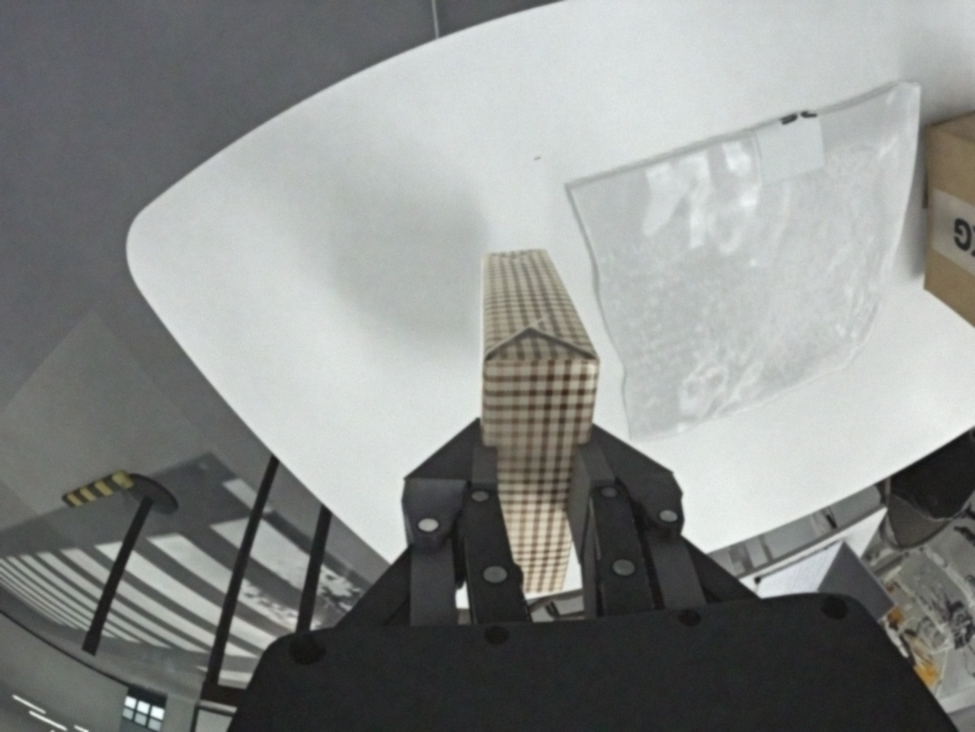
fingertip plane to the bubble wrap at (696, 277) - 130 millimetres
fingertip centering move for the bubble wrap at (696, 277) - 113 millimetres to the right, then 43 millimetres up
